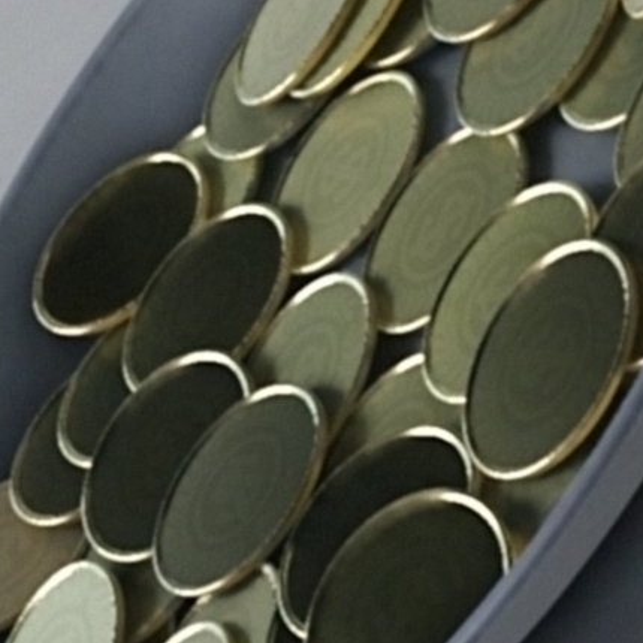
What distance is there between the gold coin at (568, 296) and pixel (554, 301)? approximately 0.003 m
Of pixel (254, 23) and the gold coin at (568, 296), which lies nearer to the camera? the gold coin at (568, 296)
Estimate how far from the lens pixel (633, 621) is. approximately 0.632 m
